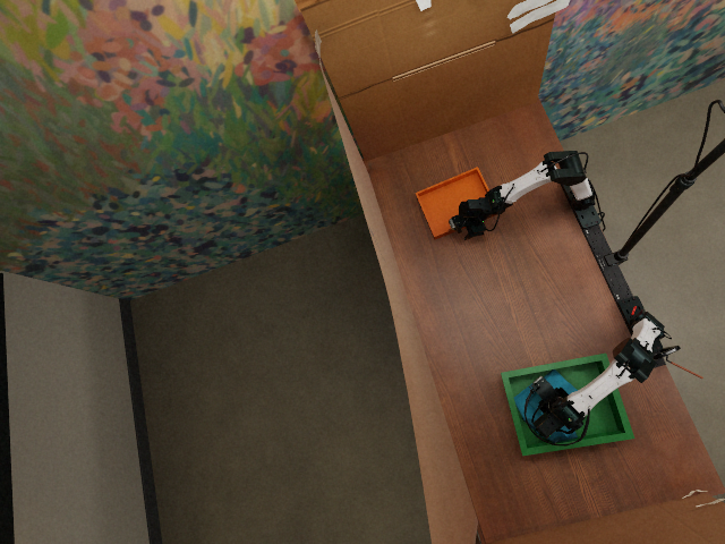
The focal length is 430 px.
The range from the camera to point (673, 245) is 7.6ft.
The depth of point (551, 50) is 5.8ft.
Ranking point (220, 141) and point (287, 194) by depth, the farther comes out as point (287, 194).
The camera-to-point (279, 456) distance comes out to 8.2ft.
